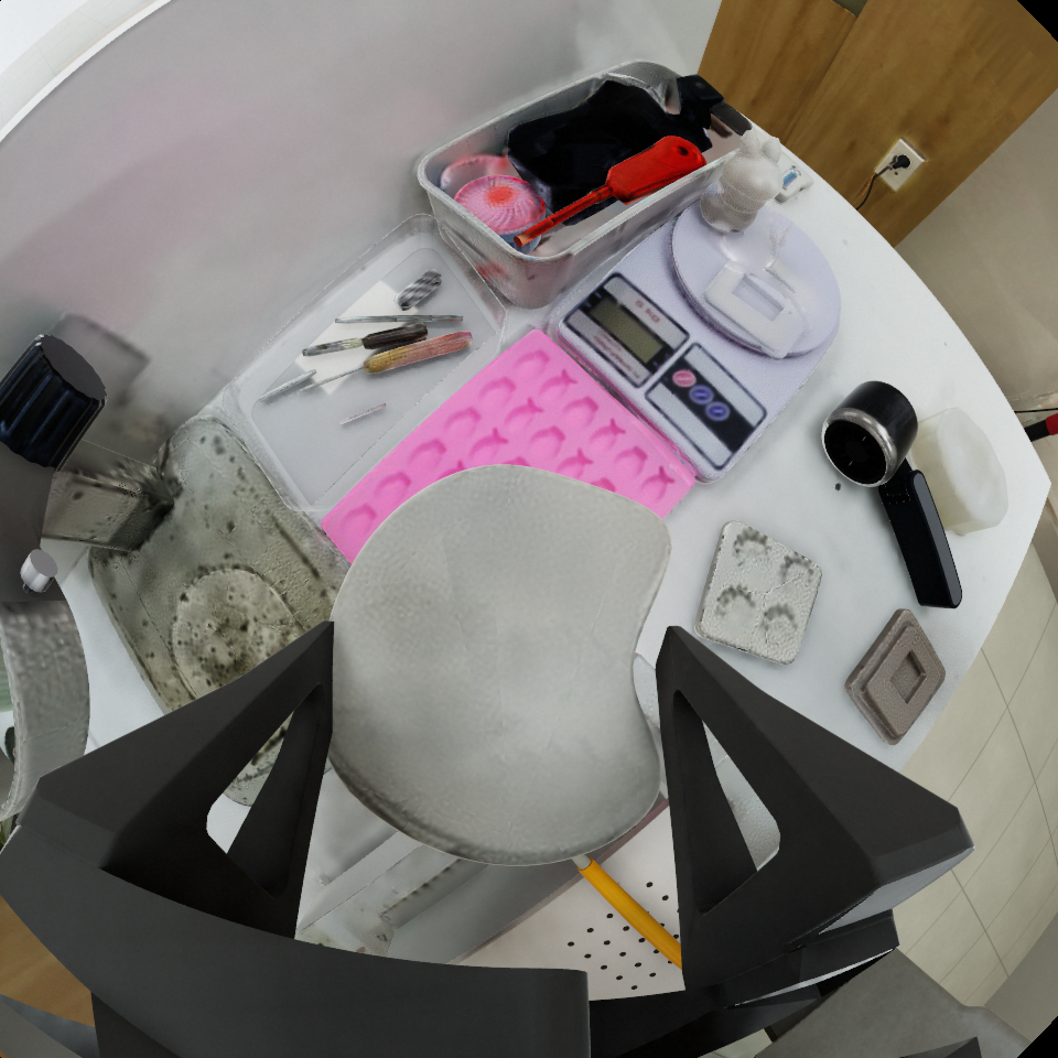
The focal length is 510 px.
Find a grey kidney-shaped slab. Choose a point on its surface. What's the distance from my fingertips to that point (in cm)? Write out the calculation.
Where the fingertips would meet: pixel (499, 647), depth: about 11.3 cm
Grey kidney-shaped slab: pixel (500, 666), depth: about 10.7 cm
Forward = object depth - fingertip depth = 10.7 - 11.3 = -0.6 cm
Right of the fingertips: about 0.0 cm
Down from the fingertips: about 0.3 cm
Straight-line distance = sqrt(forward^2 + right^2 + down^2) = sqrt((-0.6)^2 + 0.0^2 + 0.3^2) = 0.7 cm
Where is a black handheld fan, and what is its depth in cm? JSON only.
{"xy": [868, 436], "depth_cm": 25.9}
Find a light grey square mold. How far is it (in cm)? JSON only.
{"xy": [753, 617], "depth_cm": 28.8}
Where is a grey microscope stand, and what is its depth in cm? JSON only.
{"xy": [212, 540], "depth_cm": 28.4}
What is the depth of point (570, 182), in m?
0.278
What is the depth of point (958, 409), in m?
0.276
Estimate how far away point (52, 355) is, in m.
0.141
